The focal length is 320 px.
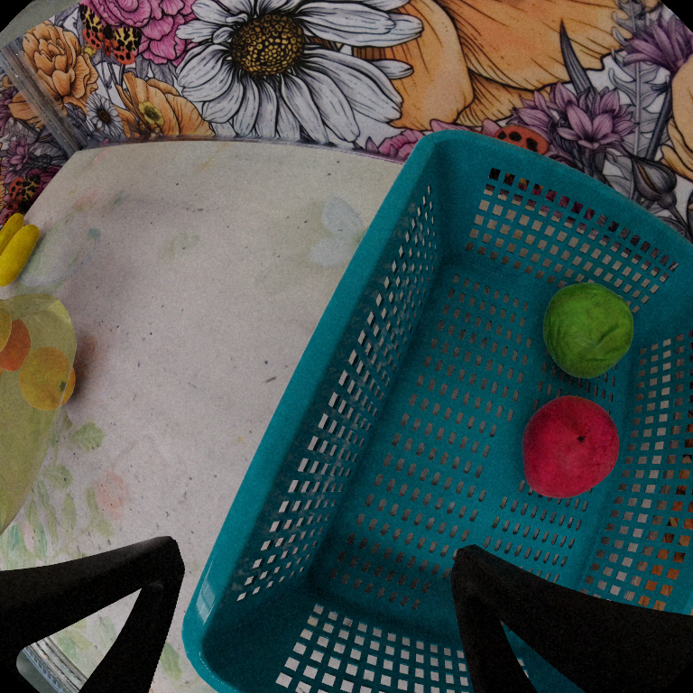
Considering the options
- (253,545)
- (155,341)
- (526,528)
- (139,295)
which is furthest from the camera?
(139,295)

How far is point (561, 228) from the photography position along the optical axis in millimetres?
184

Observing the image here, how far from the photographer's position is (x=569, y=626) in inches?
0.97

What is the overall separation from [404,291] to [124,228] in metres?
0.363

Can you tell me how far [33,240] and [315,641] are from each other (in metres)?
0.654

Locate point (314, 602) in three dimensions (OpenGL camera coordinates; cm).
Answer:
(-2.1, -16.9, -16.5)

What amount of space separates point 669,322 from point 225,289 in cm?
38.4

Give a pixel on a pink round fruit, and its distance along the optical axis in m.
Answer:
[565, 467], 0.141 m

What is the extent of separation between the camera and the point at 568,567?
0.161 m

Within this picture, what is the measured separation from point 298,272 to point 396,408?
138 mm

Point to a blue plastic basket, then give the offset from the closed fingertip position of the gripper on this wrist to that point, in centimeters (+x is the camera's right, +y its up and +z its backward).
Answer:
(454, 166), offset (8.1, 17.8, -11.6)

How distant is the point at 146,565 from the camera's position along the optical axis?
5.1 cm

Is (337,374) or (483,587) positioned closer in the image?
(483,587)

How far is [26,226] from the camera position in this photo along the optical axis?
1.055 feet

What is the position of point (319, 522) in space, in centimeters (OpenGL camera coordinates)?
(-1.6, -10.5, -17.2)

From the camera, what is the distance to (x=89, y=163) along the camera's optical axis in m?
0.418

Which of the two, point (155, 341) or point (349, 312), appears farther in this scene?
point (155, 341)

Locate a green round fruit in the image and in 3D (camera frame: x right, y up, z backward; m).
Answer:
(605,334), at (0.166, 0.008, -0.160)

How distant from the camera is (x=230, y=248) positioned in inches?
11.19

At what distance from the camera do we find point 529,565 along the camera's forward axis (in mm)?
168
